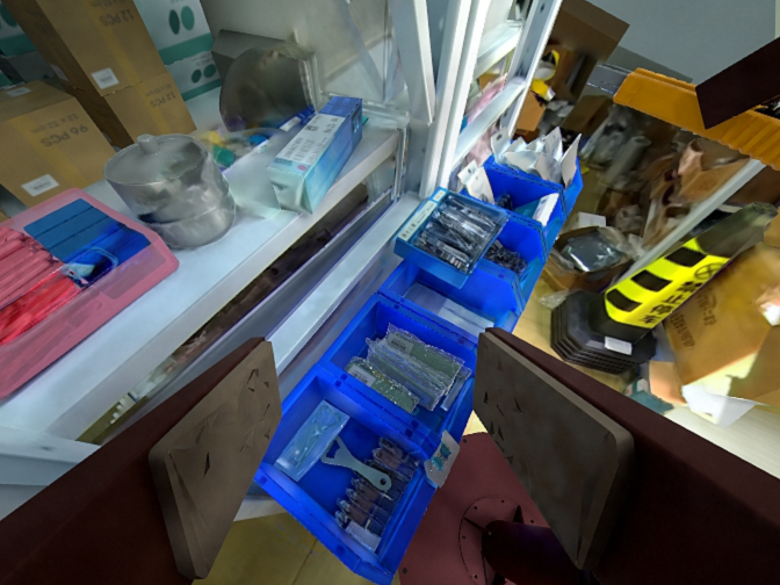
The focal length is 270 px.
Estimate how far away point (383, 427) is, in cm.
29.1
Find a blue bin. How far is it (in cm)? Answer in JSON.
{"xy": [375, 323], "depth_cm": 38.8}
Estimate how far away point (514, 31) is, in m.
0.538
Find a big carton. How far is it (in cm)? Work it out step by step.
Pixel: (726, 358)
Edges: (728, 263), (728, 425)
Size in pixels = 425 - 263 = 162 px
Physical size ≈ 52.0 cm
Distance = focal length · physical size / size in pixels = 270 · 52.0 / 162 = 86.7 cm
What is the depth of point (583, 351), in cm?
123.2
